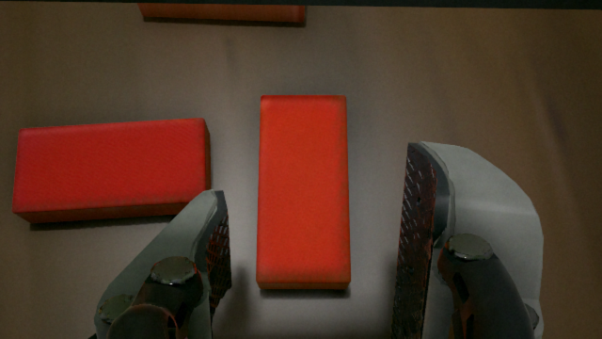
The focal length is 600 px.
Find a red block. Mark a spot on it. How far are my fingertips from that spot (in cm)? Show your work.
Where the fingertips would meet: pixel (312, 206), depth ≈ 16.0 cm
Red block: pixel (308, 151), depth ≈ 19.4 cm
Forward = object depth − fingertip depth = 19.4 − 16.0 = 3.4 cm
Right of the fingertips ≈ -0.1 cm
Down from the fingertips ≈ -1.6 cm
Straight-line distance = √(forward² + right² + down²) = √(3.4² + (-0.1)² + (-1.6)²) = 3.8 cm
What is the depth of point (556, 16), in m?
0.227
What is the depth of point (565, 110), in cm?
21.5
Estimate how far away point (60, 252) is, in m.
0.197
